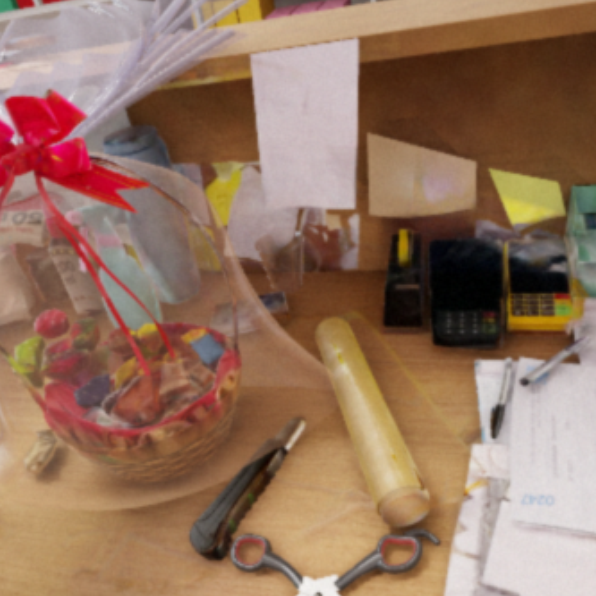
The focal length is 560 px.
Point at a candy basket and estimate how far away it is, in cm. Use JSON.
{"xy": [58, 229], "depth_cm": 41.1}
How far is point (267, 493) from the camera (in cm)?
52.7
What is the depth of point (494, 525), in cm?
45.4
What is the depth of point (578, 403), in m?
0.529
